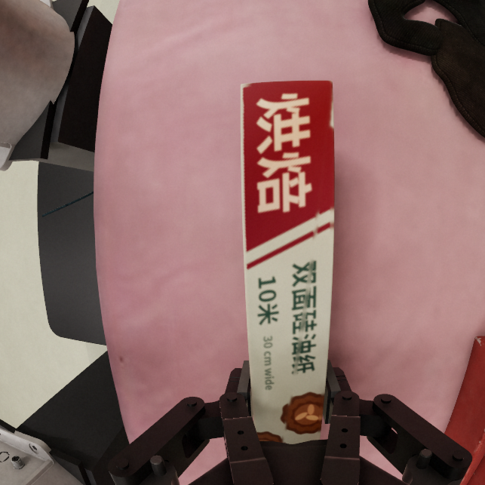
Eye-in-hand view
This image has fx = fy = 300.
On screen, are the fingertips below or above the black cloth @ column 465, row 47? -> below
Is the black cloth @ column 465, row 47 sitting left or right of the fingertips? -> right
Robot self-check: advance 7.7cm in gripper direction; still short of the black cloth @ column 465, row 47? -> no
